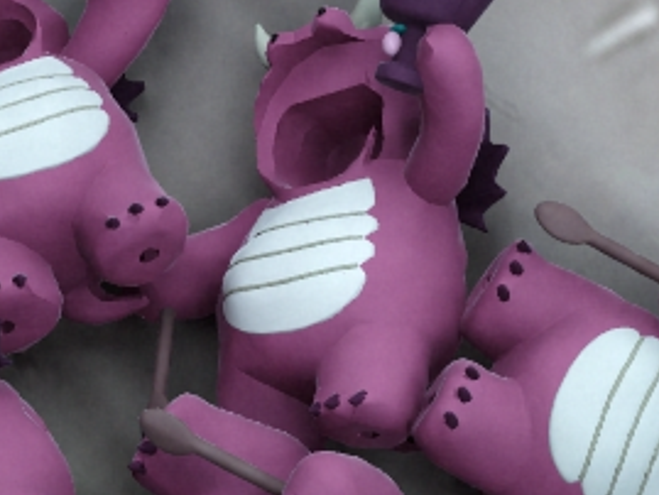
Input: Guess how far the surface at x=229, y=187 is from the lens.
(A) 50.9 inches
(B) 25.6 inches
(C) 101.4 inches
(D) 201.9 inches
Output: (B)
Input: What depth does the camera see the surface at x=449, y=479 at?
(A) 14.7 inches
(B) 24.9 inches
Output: (B)
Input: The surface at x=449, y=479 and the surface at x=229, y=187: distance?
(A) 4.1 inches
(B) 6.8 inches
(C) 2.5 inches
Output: (C)
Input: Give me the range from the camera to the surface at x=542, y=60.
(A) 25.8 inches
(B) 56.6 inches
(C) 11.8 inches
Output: (A)
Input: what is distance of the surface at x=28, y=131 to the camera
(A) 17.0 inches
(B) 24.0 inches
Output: (B)
